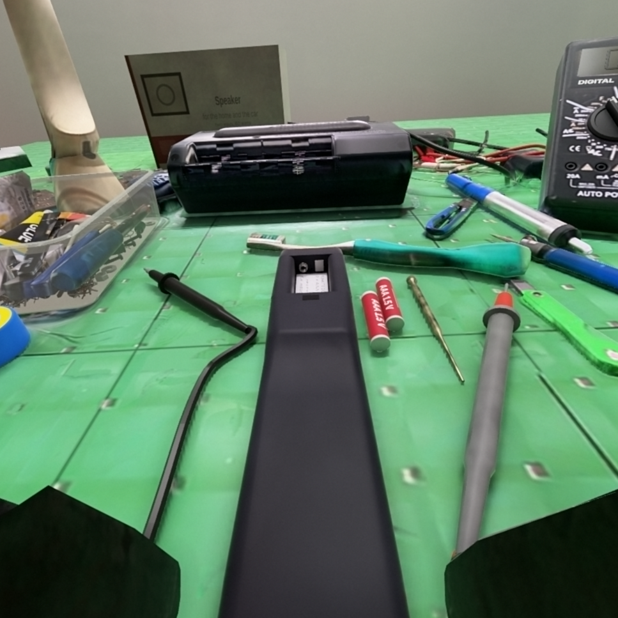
[request] Camera-to-cream cylindrical column at (41, 41) range in cm?
[reply] 28.0 cm
[request] Measured from the camera, is the black multimeter probe at (177, 289) farther than the grey multimeter probe at (479, 471)? (yes/no)
[reply] Yes
[request] Could you tell me how far apart the black multimeter probe at (177, 289) and the spot at (197, 2) really are in cm?
[reply] 93.5 cm
[request] What's the depth to the black remote control at (319, 454) in cm?
[reply] 11.2 cm
[request] Find the distance between the spot at (374, 503) and the black remote control at (319, 454). Report lengths in cm.
[reply] 2.2 cm
